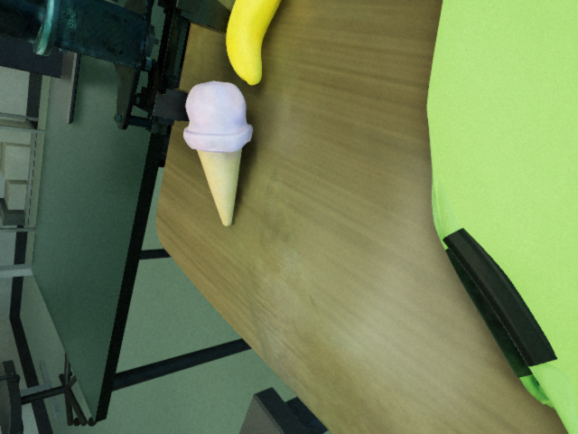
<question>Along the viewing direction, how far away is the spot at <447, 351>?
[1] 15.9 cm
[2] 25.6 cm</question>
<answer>1</answer>
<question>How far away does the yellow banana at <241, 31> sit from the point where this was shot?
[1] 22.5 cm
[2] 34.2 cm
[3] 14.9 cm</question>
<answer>1</answer>
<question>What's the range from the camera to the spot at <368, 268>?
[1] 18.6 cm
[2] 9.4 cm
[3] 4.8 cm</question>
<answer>1</answer>
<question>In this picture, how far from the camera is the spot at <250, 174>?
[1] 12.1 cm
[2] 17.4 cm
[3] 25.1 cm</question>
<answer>3</answer>
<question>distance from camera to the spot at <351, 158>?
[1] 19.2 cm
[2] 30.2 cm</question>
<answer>1</answer>
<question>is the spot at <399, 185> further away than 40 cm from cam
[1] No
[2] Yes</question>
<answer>1</answer>
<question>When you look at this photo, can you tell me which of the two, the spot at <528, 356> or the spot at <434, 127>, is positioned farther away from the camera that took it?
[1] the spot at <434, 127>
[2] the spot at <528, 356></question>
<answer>1</answer>
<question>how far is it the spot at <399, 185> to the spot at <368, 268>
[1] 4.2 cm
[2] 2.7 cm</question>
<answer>1</answer>
